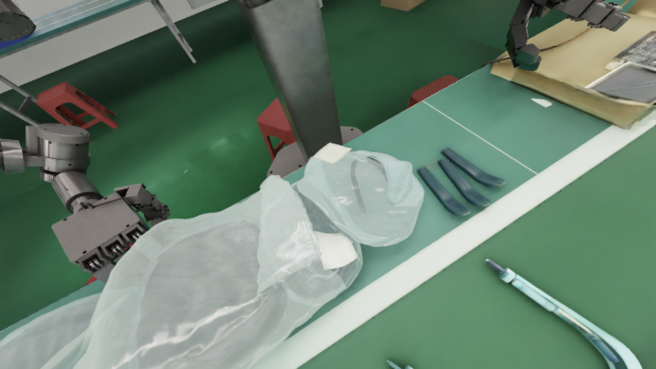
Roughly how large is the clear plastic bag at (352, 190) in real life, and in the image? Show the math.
Physical size: about 23.0 cm
Endpoints: (304, 173), (418, 214)
Apparent size = sqrt((418 - 304)^2 + (214 - 173)^2) = 121 px
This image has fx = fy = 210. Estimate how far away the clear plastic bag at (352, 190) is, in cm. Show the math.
Depth = focal length * physical size / apparent size = 210 * 23.0 / 121 = 39.9 cm
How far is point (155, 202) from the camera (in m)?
0.43
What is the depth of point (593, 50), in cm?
53.8
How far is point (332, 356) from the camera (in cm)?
31.4
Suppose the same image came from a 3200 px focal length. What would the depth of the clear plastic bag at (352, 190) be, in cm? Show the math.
Depth = focal length * physical size / apparent size = 3200 * 23.0 / 121 = 608.3 cm
